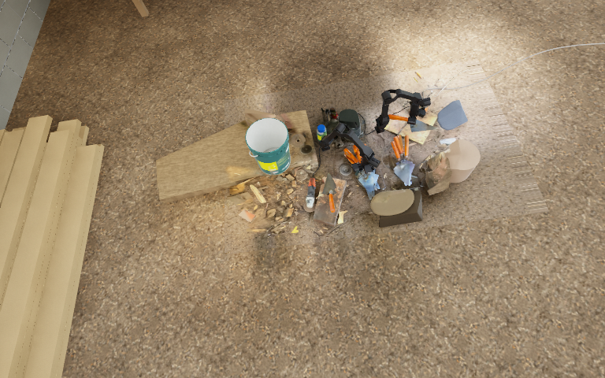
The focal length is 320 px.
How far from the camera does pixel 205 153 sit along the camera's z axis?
2.664 meters

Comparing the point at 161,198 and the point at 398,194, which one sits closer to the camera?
the point at 398,194

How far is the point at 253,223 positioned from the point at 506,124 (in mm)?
2149

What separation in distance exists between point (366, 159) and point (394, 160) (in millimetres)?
447

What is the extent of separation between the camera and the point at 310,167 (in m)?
2.589

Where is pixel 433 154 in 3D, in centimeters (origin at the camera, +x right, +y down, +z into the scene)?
(102.4, -26.8, 251.8)

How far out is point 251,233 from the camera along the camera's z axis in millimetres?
2424

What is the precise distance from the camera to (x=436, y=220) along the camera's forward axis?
229.7cm

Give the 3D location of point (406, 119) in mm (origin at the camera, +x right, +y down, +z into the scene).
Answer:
(802, -540, 2496)

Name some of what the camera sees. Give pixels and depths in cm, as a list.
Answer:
- beige cylinder [461,162]: 223.7 cm
- green plastic bucket [270,135]: 247.7 cm
- trowel [370,179]: 245.7 cm
- wooden plank [228,150]: 265.6 cm
- brown rectangular block [324,210]: 236.3 cm

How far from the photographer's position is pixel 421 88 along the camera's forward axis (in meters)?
2.817

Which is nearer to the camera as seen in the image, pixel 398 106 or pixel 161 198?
pixel 161 198

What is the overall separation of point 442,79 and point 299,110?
50.45 inches

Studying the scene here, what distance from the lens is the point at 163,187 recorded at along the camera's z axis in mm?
2578

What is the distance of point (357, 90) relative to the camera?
2892 mm

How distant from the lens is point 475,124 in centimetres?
259.9

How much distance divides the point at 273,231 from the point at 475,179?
1.545 meters

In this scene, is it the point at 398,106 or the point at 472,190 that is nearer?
the point at 472,190
